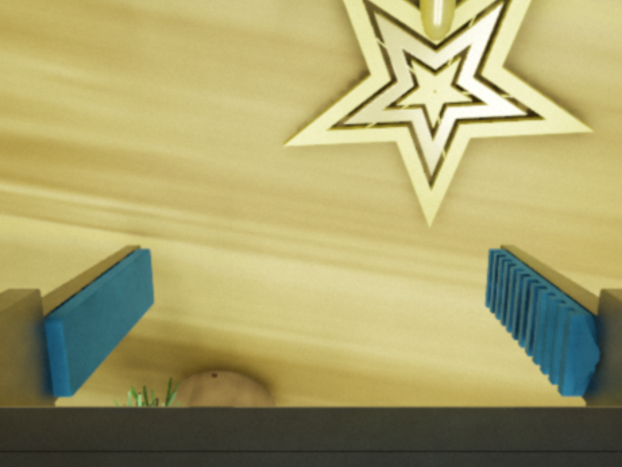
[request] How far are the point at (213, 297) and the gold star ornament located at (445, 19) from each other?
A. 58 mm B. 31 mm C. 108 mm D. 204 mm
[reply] D.
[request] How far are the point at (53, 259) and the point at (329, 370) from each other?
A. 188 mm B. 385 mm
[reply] A.
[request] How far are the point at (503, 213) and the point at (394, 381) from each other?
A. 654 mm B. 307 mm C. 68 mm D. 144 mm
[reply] D.
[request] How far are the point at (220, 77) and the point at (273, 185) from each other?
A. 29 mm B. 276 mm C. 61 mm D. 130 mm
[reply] C.
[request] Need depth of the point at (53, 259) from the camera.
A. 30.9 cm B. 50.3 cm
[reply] A.
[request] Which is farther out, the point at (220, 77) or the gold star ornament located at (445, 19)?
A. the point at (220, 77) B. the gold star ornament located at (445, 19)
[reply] A.
